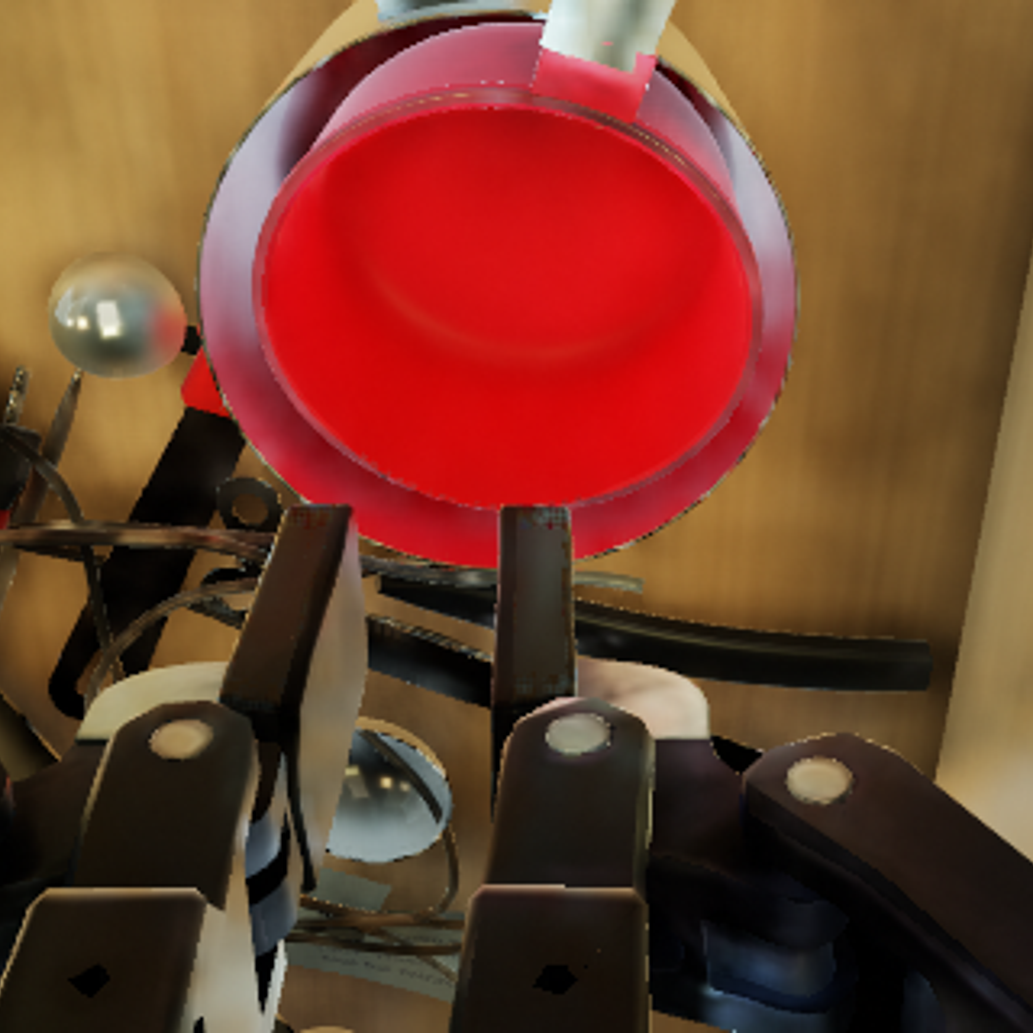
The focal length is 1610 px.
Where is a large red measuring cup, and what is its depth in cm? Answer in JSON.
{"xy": [598, 253], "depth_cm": 25.8}
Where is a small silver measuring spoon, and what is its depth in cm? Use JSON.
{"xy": [146, 321], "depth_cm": 26.6}
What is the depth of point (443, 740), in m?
0.330
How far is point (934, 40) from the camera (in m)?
0.248
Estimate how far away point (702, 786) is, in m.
0.129
